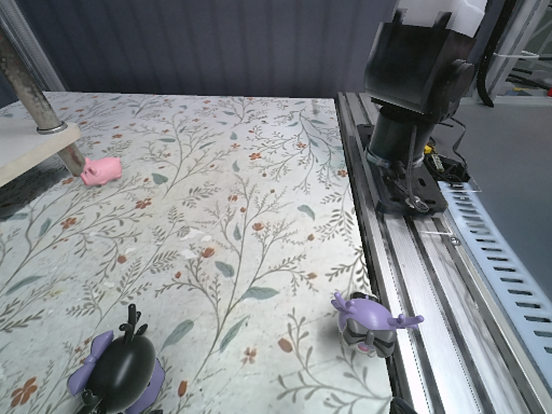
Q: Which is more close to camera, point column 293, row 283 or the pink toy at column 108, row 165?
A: Between point column 293, row 283 and the pink toy at column 108, row 165, the lens is nearest to point column 293, row 283.
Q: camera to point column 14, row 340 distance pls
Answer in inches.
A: Relative to the camera, point column 14, row 340 sits at a depth of 7 inches.
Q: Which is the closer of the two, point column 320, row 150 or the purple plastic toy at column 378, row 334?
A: Point column 320, row 150 and the purple plastic toy at column 378, row 334 differ in depth, and the closer of them is the purple plastic toy at column 378, row 334.
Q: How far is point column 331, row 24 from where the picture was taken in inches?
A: Along the camera's viewing axis, point column 331, row 24 is 19 inches out.
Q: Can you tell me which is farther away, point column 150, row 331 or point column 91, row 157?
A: Looking at point column 150, row 331 and point column 91, row 157, the one further back is point column 91, row 157.
